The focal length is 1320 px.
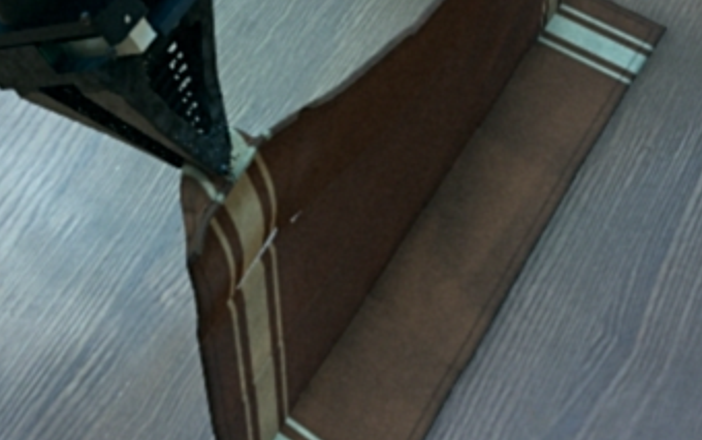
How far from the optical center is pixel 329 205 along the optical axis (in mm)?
675

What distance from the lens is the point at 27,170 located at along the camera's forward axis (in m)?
0.911

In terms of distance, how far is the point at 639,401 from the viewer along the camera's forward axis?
808 mm

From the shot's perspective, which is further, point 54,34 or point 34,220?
point 34,220

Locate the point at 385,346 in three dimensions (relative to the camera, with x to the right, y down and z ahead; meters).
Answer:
(0.020, 0.076, 0.805)

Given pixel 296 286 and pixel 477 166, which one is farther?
pixel 477 166

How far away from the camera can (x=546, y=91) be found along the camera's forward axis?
939 millimetres

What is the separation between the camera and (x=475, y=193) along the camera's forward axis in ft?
2.899

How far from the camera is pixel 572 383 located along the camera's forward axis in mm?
815

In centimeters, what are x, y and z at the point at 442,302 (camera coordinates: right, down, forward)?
(5.7, 5.1, 83.2)

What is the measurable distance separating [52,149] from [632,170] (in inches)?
15.80

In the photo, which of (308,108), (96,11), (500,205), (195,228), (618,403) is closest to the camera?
(96,11)

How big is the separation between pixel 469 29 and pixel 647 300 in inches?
8.35

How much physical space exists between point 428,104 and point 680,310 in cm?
22.0

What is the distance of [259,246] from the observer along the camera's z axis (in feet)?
2.000

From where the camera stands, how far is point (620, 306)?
84.7 centimetres

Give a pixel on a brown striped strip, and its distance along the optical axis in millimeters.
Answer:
[345,418], 776 millimeters

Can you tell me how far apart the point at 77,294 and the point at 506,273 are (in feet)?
0.909
